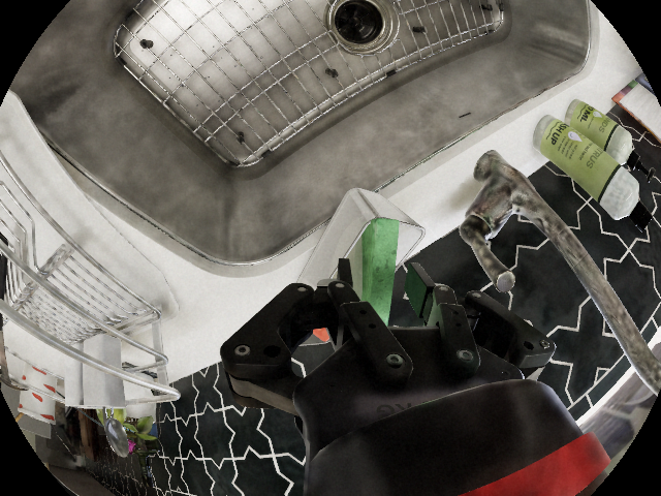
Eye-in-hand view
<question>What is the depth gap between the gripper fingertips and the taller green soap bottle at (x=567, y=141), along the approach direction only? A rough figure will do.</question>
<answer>~8 cm</answer>
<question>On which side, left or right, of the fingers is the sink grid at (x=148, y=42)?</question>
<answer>left</answer>
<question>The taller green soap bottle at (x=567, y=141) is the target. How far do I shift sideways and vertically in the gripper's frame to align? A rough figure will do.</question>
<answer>27 cm right and 14 cm up</answer>
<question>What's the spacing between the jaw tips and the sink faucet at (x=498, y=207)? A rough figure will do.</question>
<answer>~16 cm</answer>
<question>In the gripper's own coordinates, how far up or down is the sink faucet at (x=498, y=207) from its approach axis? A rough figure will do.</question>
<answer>4 cm up</answer>
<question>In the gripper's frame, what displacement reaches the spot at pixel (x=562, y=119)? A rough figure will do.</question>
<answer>34 cm right, 19 cm up and 14 cm forward</answer>
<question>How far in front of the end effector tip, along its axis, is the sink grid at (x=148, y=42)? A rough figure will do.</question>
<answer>~12 cm</answer>
